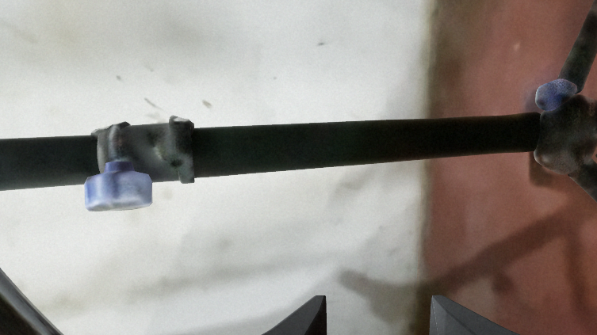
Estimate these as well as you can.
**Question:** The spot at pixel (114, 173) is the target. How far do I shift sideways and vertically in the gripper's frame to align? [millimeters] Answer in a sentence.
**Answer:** The sideways and vertical offset from the gripper's axis to the spot at pixel (114, 173) is 180 millimeters left and 27 millimeters down.

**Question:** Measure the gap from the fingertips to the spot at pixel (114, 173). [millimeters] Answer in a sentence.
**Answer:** I estimate 282 millimeters.

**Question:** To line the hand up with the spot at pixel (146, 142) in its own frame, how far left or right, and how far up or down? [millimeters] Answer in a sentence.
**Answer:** The gripper should go 175 millimeters left and 14 millimeters down.

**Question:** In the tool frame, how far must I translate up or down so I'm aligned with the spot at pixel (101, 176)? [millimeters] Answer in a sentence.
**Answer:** The gripper's vertical error to the spot at pixel (101, 176), expressed in its own frame, is 29 millimeters down.

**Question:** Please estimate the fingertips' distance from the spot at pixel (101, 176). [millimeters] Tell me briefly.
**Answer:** Roughly 287 millimeters.

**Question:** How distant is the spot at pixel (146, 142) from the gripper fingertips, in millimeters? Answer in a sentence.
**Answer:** The spot at pixel (146, 142) is 313 millimeters away.

